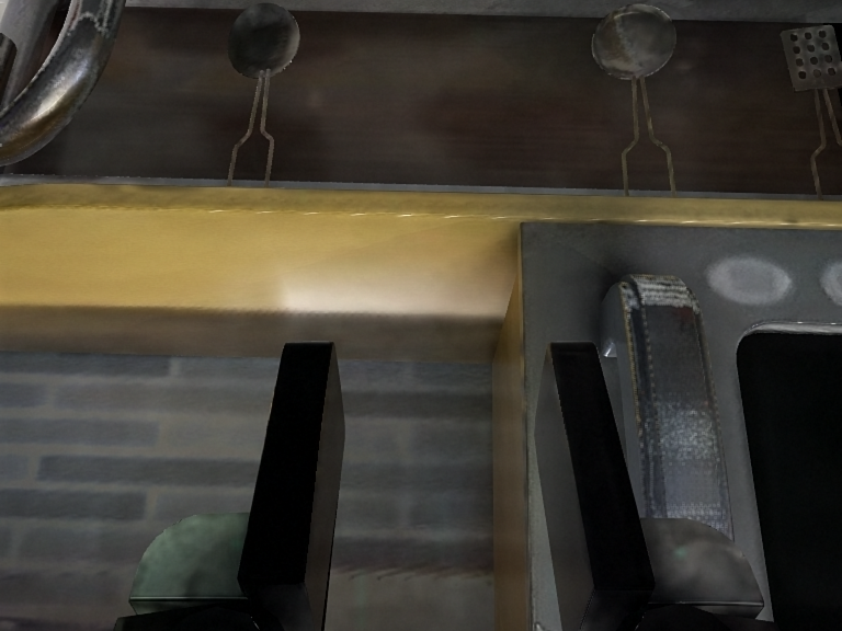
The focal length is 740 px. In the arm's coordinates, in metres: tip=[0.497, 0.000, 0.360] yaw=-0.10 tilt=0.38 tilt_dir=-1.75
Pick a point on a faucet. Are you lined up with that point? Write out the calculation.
Faucet: at (94, 37)
Going straight down, the gripper lands: above the image
Error right in the image ≈ -0.132 m
Error up in the image ≈ -0.114 m
Image right, in the arm's axes = (cos(yaw), sin(yaw)) = (cos(-0.10), sin(-0.10)) = (0.995, -0.100)
Image up, in the arm's axes = (-sin(yaw), cos(yaw)) = (0.100, 0.995)
Move = error right × image right + error up × image up = -0.132 × (0.995, -0.100) + (-0.114) × (0.100, 0.995) = (-0.143, -0.100) m
Target = tip + move = (0.497, 0.000) + (-0.143, -0.100) = (0.354, -0.100) m
Distance to move = √((-0.143)² + (-0.100)²) = 0.174 m
Lined up (within 0.02 m)? 0.174 ≥ 0.02, so no
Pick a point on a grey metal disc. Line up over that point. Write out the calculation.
Grey metal disc: at (638, 42)
Going straight down, the gripper lands: above the image
Error right in the image ≈ 0.104 m
Error up in the image ≈ -0.199 m
Image right, in the arm's axes = (cos(yaw), sin(yaw)) = (cos(-0.10), sin(-0.10)) = (0.995, -0.100)
Image up, in the arm's axes = (-sin(yaw), cos(yaw)) = (0.100, 0.995)
Move = error right × image right + error up × image up = 0.104 × (0.995, -0.100) + (-0.199) × (0.100, 0.995) = (0.084, -0.208) m
Target = tip + move = (0.497, 0.000) + (0.084, -0.208) = (0.581, -0.208) m
Distance to move = √(0.084² + (-0.208)²) = 0.224 m
Lined up to begin with (within 0.02 m)? 0.224 ≥ 0.02, so no
